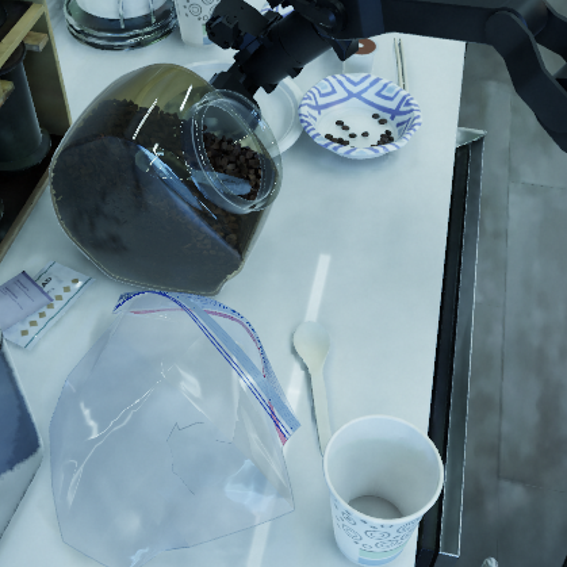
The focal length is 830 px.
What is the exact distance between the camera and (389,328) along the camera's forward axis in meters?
0.84

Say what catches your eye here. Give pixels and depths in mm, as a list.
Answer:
- patterned paper bowl (387, 100): 1054 mm
- glass container (160, 199): 758 mm
- paper towel holder (152, 20): 1147 mm
- paper cup (398, 489): 691 mm
- clear zip bag (182, 441): 651 mm

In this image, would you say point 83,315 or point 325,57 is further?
point 325,57

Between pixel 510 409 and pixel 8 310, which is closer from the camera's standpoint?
pixel 8 310

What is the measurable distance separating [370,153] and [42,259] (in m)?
0.39

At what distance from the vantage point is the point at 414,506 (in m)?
0.67

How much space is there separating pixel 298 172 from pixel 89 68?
35.8cm

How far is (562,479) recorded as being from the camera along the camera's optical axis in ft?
5.54

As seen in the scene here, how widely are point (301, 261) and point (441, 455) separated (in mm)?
248

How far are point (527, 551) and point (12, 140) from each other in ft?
3.98

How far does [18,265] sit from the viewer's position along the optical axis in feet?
2.92

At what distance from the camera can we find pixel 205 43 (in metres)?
1.16

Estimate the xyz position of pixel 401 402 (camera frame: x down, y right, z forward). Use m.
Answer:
(0.111, 0.110, 0.784)

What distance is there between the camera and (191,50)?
1.17 m

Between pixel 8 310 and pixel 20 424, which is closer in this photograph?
pixel 20 424

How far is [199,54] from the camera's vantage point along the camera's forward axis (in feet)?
3.80

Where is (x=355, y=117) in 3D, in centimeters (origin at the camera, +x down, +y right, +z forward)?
(-21.4, 9.2, 106.4)

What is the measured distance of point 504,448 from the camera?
5.688ft
